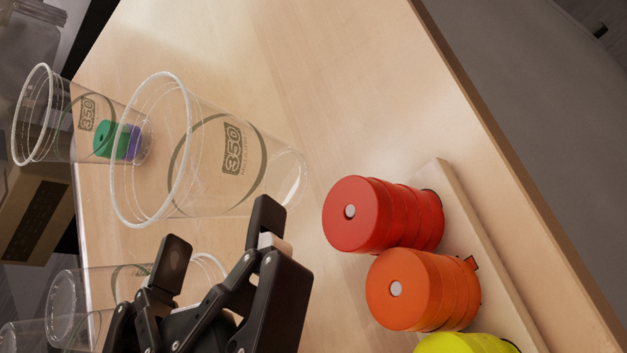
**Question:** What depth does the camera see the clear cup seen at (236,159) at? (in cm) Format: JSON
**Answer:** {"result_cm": 34.5}

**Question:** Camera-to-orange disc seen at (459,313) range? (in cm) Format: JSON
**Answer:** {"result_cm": 26.8}

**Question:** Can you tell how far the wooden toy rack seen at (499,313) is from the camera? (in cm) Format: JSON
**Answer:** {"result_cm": 27.0}

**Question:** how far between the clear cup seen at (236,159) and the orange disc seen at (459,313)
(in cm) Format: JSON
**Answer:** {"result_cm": 15.4}

